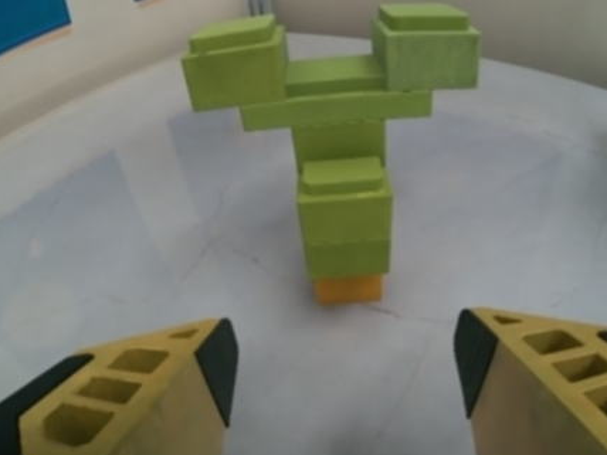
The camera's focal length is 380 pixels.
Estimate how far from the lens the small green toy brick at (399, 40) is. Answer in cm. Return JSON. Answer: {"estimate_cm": 10.2}
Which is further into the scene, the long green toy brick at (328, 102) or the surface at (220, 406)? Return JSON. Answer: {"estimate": "long green toy brick at (328, 102)"}
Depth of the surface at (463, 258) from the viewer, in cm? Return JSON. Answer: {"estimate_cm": 19.5}
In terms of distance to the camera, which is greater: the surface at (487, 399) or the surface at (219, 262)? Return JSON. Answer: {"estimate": "surface at (219, 262)"}
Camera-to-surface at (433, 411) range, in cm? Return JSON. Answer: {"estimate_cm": 13.6}
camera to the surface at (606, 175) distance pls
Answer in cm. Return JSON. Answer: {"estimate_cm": 22.9}
